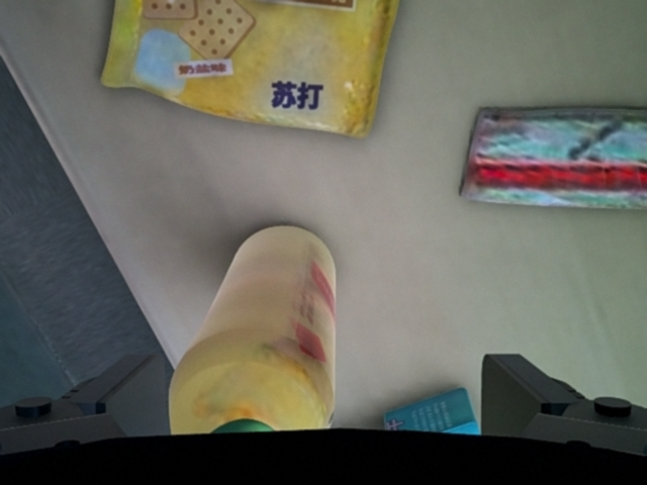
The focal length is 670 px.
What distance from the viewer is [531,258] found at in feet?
1.368

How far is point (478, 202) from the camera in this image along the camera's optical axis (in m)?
0.406

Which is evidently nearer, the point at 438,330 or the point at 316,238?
the point at 316,238

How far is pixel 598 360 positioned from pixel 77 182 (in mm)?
350

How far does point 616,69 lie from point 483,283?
0.147 meters

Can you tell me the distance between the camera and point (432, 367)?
0.441 m

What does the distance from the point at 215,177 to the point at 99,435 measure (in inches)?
13.30

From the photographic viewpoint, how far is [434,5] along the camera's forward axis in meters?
0.371

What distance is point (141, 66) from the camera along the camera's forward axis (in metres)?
0.364

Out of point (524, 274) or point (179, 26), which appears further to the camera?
point (524, 274)

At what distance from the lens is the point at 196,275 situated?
0.422 meters

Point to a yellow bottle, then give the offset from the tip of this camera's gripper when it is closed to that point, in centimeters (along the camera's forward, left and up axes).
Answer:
[253,335], offset (11.1, 2.6, -0.2)

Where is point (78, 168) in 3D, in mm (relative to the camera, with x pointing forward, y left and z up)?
(401, 147, 44)

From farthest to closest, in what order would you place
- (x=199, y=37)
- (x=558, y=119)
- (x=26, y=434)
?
(x=558, y=119) > (x=199, y=37) > (x=26, y=434)

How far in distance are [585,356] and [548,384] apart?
35.4 cm

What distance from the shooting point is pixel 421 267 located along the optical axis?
0.419 meters

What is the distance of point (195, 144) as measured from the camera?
1.300 ft

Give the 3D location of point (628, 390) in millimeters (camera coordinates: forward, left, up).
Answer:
(446, -203, -99)
